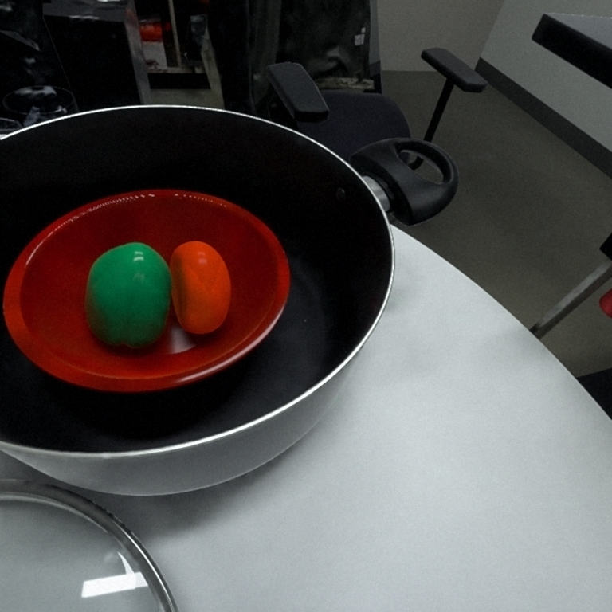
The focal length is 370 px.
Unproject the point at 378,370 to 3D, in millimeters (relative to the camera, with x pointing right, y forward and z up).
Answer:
(54, 271, -48)

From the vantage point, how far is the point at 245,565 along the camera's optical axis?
190mm

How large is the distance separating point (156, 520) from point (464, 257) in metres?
1.481

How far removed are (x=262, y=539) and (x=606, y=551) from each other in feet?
0.661

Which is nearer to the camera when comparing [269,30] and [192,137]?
[192,137]

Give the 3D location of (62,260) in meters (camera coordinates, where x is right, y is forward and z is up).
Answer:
(-0.159, 0.239, 0.030)

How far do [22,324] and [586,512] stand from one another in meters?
0.346

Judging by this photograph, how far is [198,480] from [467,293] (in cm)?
26.9

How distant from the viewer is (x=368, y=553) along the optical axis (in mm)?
200

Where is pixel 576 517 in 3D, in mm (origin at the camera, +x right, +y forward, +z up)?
(166, 224, -130)

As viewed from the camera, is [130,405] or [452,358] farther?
[452,358]

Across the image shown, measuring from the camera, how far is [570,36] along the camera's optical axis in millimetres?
281

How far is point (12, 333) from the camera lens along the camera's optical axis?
188mm

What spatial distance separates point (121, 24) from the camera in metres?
1.080

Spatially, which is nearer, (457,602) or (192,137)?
(457,602)

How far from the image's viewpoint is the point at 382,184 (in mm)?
245

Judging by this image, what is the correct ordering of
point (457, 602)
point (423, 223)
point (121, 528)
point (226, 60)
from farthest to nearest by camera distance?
point (423, 223) > point (226, 60) > point (457, 602) > point (121, 528)

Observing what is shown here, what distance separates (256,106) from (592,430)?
1.389 m

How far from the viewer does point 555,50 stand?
0.294 metres

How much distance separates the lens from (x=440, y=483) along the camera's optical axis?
8.92 inches

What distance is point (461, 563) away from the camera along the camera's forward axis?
202 mm

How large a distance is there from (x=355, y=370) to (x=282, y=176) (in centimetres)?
16.1

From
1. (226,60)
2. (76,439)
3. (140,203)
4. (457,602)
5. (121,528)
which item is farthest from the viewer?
(226,60)
